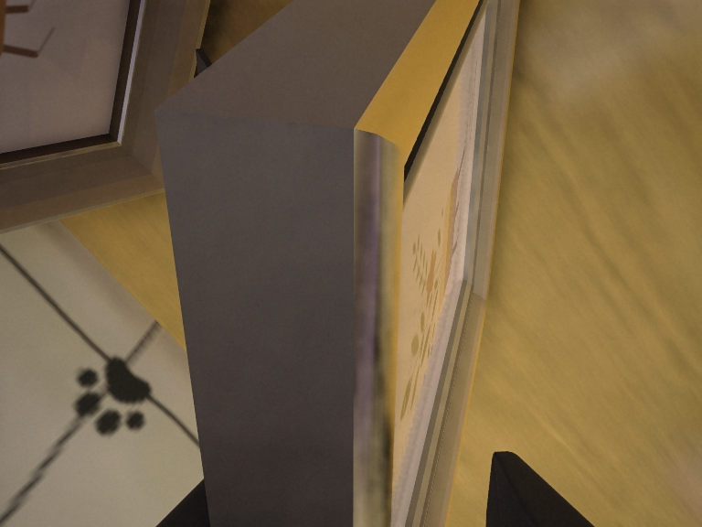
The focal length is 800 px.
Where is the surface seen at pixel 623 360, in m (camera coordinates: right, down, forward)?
(0.097, 0.034, 0.285)

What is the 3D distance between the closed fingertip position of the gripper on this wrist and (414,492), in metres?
0.070

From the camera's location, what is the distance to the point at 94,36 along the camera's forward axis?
236 millimetres

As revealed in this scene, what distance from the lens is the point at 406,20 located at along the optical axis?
79 millimetres

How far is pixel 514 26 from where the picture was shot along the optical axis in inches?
9.14

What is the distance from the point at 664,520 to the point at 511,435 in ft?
0.229

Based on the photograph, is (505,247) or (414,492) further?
(505,247)

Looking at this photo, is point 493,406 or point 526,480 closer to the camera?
point 526,480

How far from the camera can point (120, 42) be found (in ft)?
0.802

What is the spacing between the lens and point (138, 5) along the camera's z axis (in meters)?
0.238

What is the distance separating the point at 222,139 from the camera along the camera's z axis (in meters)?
0.058

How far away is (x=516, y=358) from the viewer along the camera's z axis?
11.69 inches

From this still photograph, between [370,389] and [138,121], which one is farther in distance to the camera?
[138,121]

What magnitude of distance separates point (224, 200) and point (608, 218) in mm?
219

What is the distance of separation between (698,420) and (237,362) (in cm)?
26.3

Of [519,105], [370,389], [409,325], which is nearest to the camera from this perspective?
[370,389]

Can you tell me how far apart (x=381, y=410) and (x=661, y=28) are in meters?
0.195

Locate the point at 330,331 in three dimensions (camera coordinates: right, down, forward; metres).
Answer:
(-0.002, 0.006, 0.065)

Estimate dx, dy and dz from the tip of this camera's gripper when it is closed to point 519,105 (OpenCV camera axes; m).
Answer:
(0.049, -0.081, 0.134)

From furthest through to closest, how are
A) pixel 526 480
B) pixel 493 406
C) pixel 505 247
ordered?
pixel 493 406, pixel 505 247, pixel 526 480

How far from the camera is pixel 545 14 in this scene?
0.763ft

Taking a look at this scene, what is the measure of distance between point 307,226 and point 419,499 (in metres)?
0.134

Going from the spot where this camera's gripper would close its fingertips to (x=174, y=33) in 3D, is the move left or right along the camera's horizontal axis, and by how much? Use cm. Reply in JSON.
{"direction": "left", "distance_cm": 5.9}

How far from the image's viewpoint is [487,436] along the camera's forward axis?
320 mm

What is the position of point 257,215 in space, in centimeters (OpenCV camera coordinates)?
(-0.7, -0.4, 6.1)

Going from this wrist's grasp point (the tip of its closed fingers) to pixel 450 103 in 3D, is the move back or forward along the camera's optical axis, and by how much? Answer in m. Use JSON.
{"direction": "forward", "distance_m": 0.041}

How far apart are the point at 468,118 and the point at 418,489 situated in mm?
91
